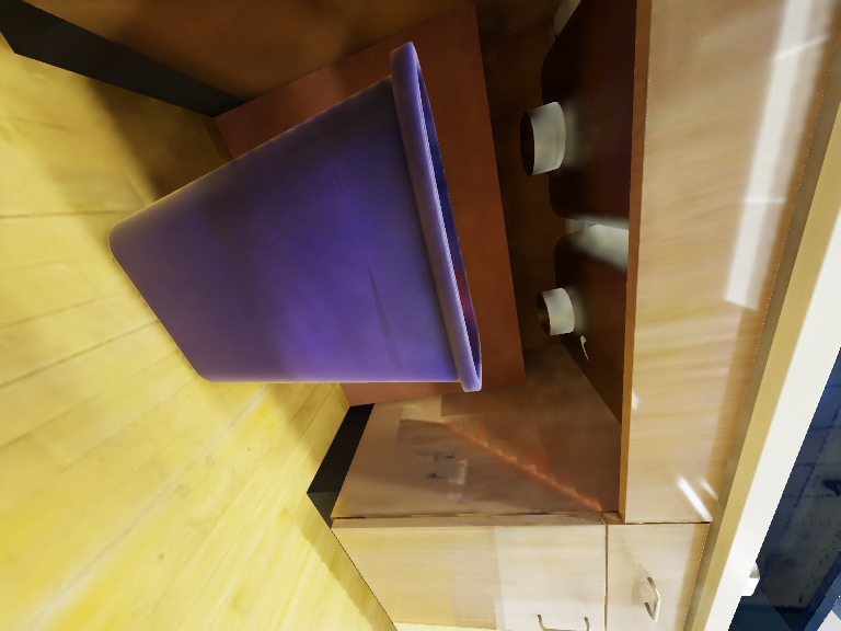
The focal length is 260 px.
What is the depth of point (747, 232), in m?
0.257
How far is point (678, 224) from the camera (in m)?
0.261
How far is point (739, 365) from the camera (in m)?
0.313
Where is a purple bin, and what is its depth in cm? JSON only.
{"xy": [243, 272], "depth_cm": 34.0}
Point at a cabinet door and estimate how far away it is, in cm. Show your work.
Pixel: (486, 574)
Edges: (359, 572), (604, 572)
Span in the image = 604 - 359 = 245 px
Actual span: about 54.8 cm
Depth = focal length * actual span / span in the image = 260 * 54.8 / 245 = 58.2 cm
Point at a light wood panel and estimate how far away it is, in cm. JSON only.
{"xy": [646, 552], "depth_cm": 48.0}
